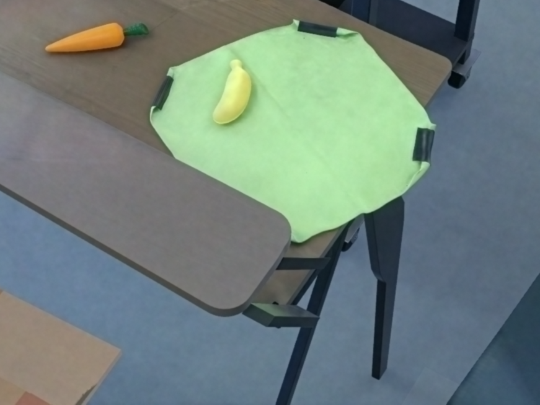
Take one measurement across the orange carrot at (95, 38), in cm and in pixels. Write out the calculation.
Physical span ≈ 12.9 cm
Edge pixels: (45, 48), (147, 28)
Apparent span = √((147 − 45)² + (48 − 28)²) = 104 px
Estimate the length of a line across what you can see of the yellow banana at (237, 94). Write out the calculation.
Physical span ≈ 3.1 cm
Edge pixels: (224, 90), (249, 98)
Apparent span = √((249 − 224)² + (98 − 90)²) = 26 px
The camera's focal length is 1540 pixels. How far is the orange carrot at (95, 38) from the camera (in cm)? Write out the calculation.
Distance = focal length × physical span / apparent span = 1540 × 12.9 / 104 = 191.0 cm
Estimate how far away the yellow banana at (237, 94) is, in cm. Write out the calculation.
Distance = focal length × physical span / apparent span = 1540 × 3.1 / 26 = 183.6 cm
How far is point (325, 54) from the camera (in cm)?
190.8
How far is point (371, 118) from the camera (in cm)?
184.6
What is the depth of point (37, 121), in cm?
168.5
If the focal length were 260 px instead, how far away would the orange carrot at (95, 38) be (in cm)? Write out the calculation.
Distance = focal length × physical span / apparent span = 260 × 12.9 / 104 = 32.2 cm
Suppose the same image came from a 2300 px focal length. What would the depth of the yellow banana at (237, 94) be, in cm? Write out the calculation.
Distance = focal length × physical span / apparent span = 2300 × 3.1 / 26 = 274.2 cm
